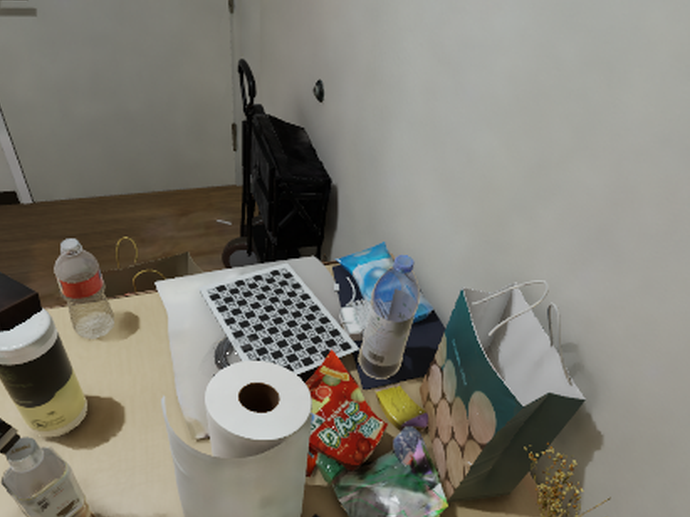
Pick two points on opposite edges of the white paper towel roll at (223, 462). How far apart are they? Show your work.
Physical size: about 16.2 cm
Edge pixels: (174, 472), (308, 446)
Apparent size = sqrt((308 - 174)^2 + (472 - 446)^2) = 136 px
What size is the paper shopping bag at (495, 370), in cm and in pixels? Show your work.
Physical size: about 29.4 cm
Edge pixels: (475, 290), (522, 478)
Apparent size = sqrt((522 - 475)^2 + (478 - 290)^2) = 194 px
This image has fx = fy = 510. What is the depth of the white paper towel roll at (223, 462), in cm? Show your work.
Depth = focal length * physical size / apparent size = 510 * 16.2 / 136 = 60.8 cm
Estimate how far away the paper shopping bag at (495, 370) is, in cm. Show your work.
Depth = focal length * physical size / apparent size = 510 * 29.4 / 194 = 77.3 cm
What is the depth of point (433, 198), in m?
1.05
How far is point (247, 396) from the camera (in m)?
0.60
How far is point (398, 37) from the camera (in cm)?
108.6
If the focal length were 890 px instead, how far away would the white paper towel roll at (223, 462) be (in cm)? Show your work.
Depth = focal length * physical size / apparent size = 890 * 16.2 / 136 = 106.0 cm
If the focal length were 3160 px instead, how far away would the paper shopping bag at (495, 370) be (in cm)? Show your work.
Depth = focal length * physical size / apparent size = 3160 * 29.4 / 194 = 478.9 cm
